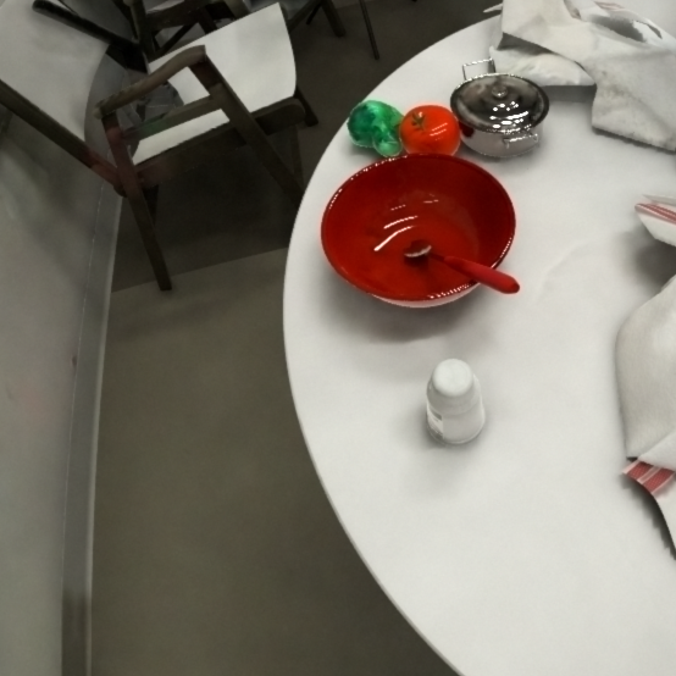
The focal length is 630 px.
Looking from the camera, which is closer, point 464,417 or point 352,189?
point 464,417

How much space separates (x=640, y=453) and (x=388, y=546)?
19.7 centimetres

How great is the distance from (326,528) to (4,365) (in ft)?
2.344

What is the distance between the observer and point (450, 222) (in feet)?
1.861

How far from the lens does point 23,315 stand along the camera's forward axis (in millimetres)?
1224

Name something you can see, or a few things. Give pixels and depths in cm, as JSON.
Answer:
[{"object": "armchair", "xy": [18, 51], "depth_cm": 112.3}]

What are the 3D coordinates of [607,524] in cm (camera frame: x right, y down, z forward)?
(19.5, 12.8, 41.3)

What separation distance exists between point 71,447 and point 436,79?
3.517 feet

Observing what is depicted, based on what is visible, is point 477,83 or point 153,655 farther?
point 153,655

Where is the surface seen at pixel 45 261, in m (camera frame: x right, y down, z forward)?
(-0.670, -0.190, 1.354)

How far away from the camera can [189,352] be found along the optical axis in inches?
58.16

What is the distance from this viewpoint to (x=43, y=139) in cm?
142.9

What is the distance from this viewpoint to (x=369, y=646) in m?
1.057

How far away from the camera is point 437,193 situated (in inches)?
22.35

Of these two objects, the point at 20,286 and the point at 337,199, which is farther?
the point at 20,286

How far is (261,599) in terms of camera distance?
1140 mm

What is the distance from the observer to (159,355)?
149.2 centimetres

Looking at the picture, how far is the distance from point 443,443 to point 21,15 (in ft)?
4.324
